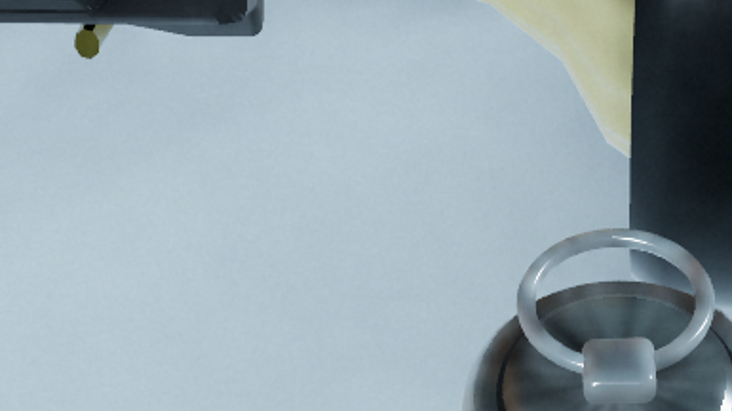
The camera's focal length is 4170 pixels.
1. Could you figure out which of the spot at pixel (685, 305) and the spot at pixel (687, 181) is farther away?
spot at pixel (687, 181)
2. Could you tell me how far apart the spot at pixel (130, 10) and the spot at pixel (687, 181) really are? I need it in m. Digits only.
0.10
3. How far are the spot at pixel (725, 286) and the spot at pixel (586, 40) from each other? I need it in m. Digits only.
0.05
4. How far back from the lens is the spot at pixel (50, 18)? I need it in m. Digits only.
0.65
5. Distance between the spot at pixel (685, 305) and the spot at pixel (666, 59) please
I need it in m. Digits only.
0.09
6. Is the camera more than 0.3 m away from the spot at pixel (666, 59)?
yes
7. Less than 0.4 m between the lens and the spot at pixel (586, 40)?
no
8. In this picture, how far from the camera is the spot at pixel (725, 286)? I need it in m. Digits only.
0.70
